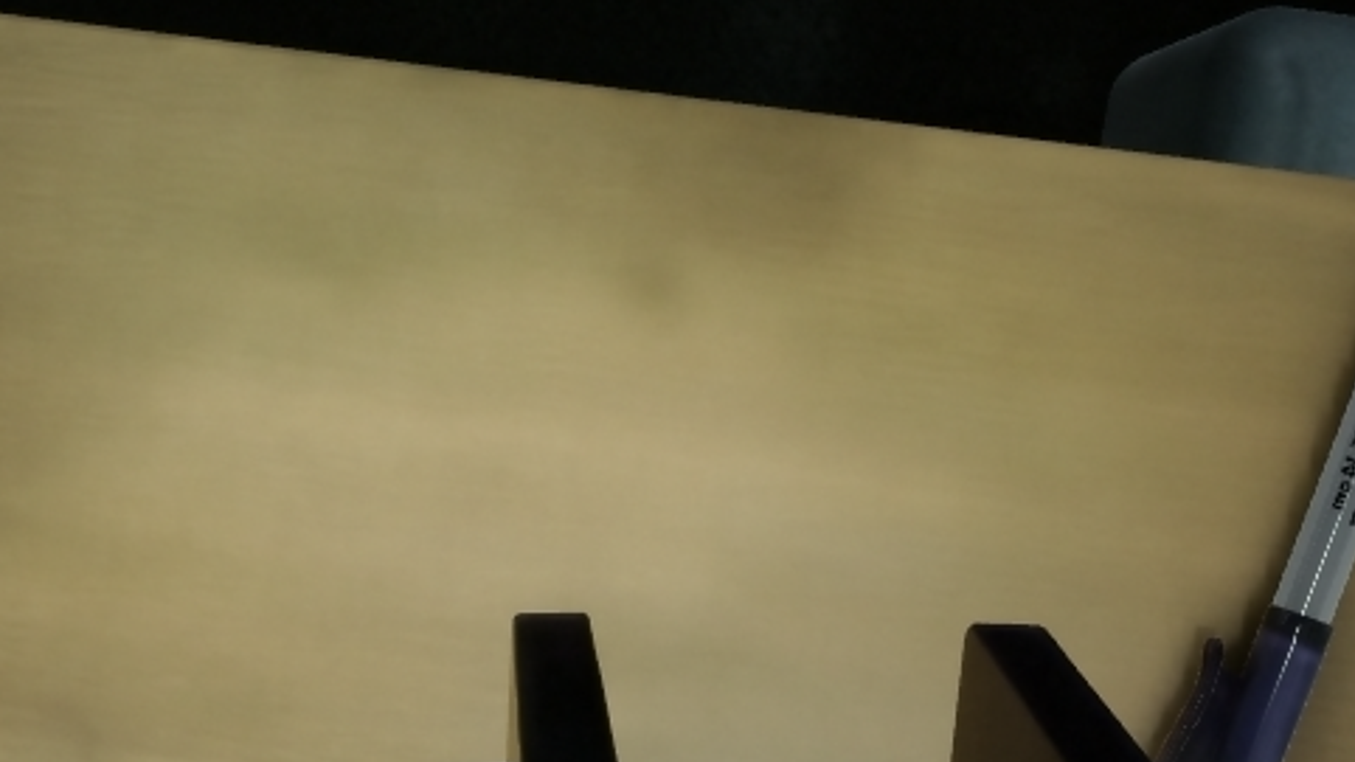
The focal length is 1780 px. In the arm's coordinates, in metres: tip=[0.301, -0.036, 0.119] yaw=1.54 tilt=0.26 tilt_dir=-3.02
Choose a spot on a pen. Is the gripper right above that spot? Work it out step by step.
Pen: pixel (1280, 673)
Spot straight below the gripper: (666, 572)
Offset right in the image ≈ 0.089 m
Offset up in the image ≈ -0.011 m
Image right, in the arm's axes = (cos(yaw), sin(yaw)) = (cos(1.54), sin(1.54)) = (0.031, 1.000)
Image up, in the arm's axes = (-sin(yaw), cos(yaw)) = (-1.000, 0.031)
Move = offset right × image right + offset up × image up = 0.089 × (0.031, 1.000) + (-0.011) × (-1.000, 0.031) = (0.014, 0.089) m
Target = tip + move = (0.301, -0.036) + (0.014, 0.089) = (0.315, 0.053) m
Distance to move = √(0.014² + 0.089²) = 0.090 m
Lined up (within 0.02 m)? 0.090 ≥ 0.02, so no
